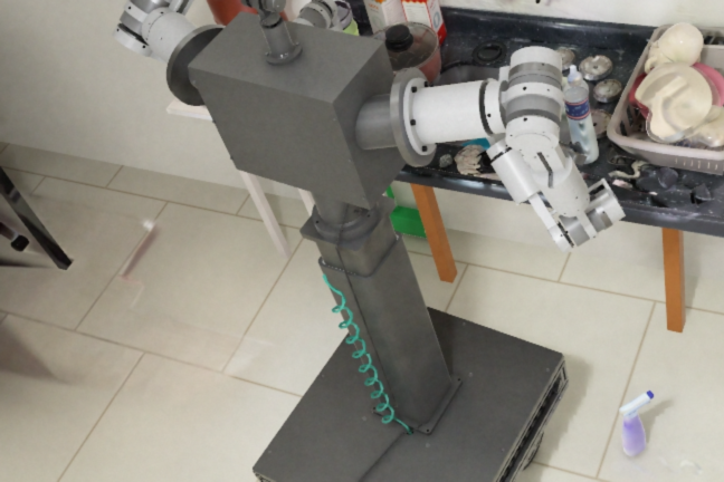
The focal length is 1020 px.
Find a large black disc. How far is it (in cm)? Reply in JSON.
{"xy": [492, 52], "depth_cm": 265.3}
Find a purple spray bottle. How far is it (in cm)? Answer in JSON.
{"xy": [631, 440], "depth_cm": 271.2}
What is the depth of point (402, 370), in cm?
232.1
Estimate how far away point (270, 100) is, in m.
1.734
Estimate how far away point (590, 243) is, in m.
3.236
